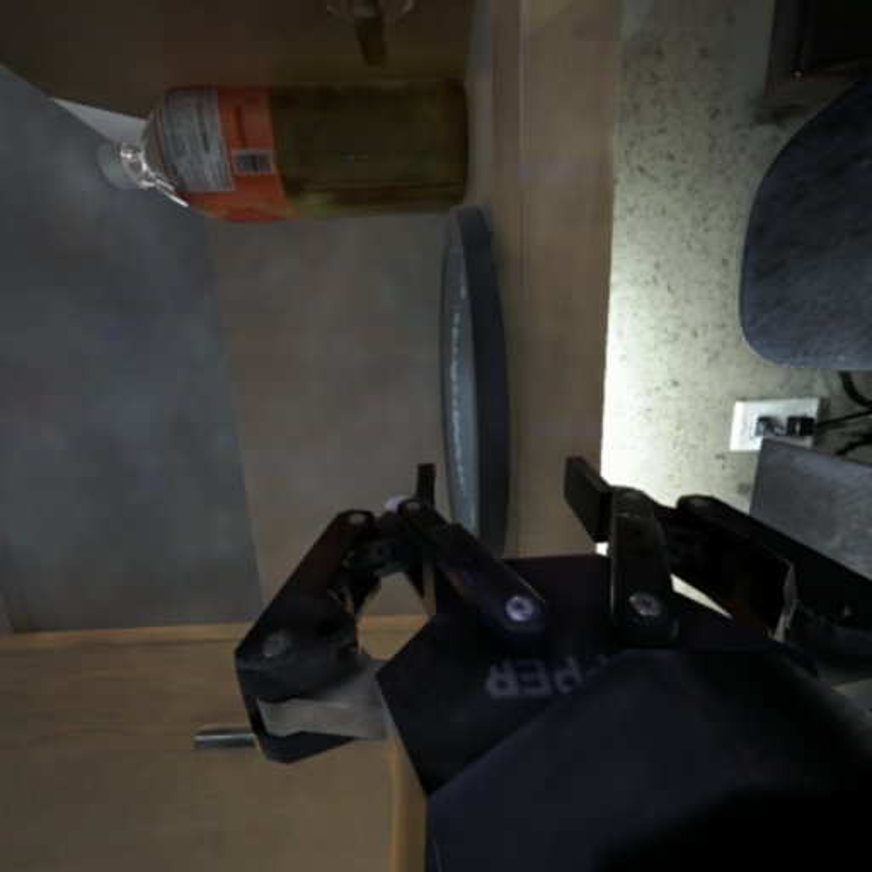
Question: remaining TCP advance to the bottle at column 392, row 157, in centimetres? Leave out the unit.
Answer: 17.0

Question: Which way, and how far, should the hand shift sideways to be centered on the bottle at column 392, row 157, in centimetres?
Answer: 6.1 to the left

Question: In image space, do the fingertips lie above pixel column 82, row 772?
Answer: yes

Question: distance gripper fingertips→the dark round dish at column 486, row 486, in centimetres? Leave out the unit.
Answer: 1.1

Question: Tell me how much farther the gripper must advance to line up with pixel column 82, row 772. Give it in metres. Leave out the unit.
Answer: 0.011

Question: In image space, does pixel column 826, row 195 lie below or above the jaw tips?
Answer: above

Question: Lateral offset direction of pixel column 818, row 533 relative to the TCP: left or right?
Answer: right

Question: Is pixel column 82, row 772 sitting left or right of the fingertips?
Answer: left

